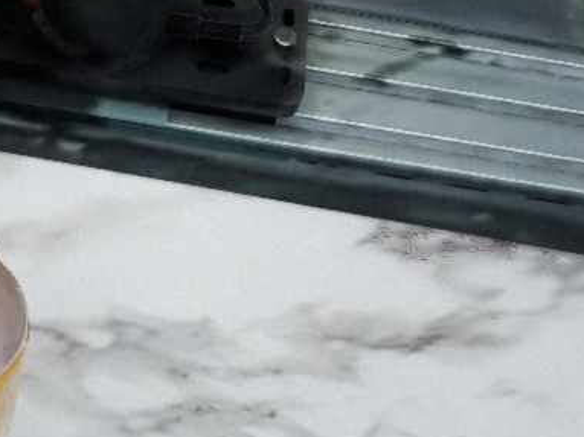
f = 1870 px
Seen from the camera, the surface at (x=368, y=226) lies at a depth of 34 inches.
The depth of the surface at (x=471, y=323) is 34 inches.
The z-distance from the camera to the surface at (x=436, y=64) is 37 inches.
